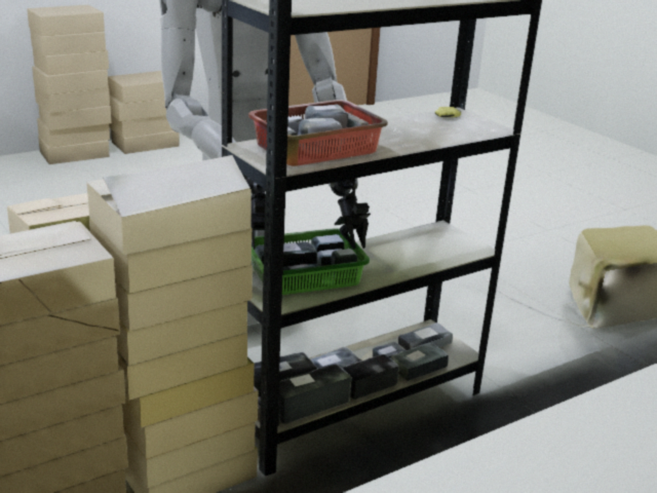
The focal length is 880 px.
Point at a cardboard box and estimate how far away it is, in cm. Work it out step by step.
Pixel: (202, 196)
Endpoints: (90, 219), (250, 192)
Apparent span = sqrt((250 - 90)^2 + (219 - 192)^2) = 162 px
True span: about 42.1 cm
Depth = focal length * true span / apparent span = 880 * 42.1 / 162 = 228.7 cm
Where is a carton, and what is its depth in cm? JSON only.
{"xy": [81, 274], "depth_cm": 210.1}
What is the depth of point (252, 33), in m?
2.981
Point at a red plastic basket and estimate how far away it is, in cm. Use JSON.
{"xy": [353, 109], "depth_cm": 260.5}
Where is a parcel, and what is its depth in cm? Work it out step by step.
Pixel: (327, 393)
Endpoints: (307, 372), (320, 412)
Apparent span = sqrt((320 - 307)^2 + (412 - 372)^2) = 42 px
True span: about 13.1 cm
Depth = focal length * true span / apparent span = 880 * 13.1 / 42 = 274.5 cm
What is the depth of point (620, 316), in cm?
362.7
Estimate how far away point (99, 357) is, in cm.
222.2
